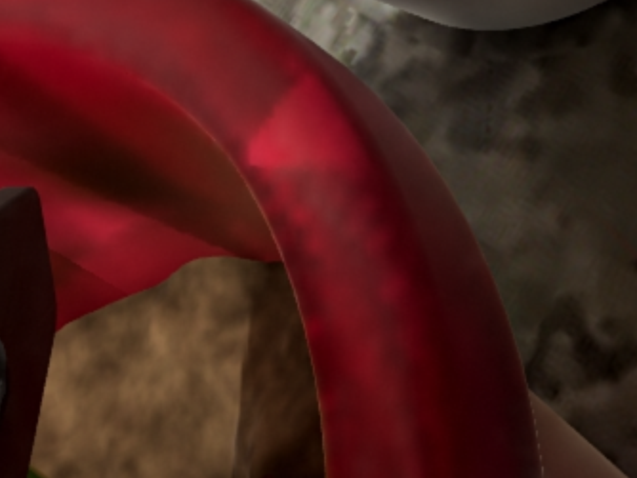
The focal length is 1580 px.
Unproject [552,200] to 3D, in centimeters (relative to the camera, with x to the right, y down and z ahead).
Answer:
(4.0, -0.6, 26.7)

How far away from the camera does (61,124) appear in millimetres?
186

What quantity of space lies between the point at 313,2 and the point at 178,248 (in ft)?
0.380

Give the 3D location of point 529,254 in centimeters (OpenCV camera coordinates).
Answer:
(3.6, 0.3, 26.6)

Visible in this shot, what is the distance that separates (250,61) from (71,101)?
0.142 feet

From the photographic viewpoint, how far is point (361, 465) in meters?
0.120

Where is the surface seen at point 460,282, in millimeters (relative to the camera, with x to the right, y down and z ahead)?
(12, 4, 131)

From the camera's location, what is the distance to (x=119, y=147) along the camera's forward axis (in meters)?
0.188

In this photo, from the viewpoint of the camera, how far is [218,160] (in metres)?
0.177

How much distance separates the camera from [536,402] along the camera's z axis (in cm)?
19.6

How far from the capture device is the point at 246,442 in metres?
0.201

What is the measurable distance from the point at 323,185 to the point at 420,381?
0.020 meters

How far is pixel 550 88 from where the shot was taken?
274 millimetres

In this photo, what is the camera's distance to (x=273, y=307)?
207 millimetres

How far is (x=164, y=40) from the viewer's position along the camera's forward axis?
150 millimetres
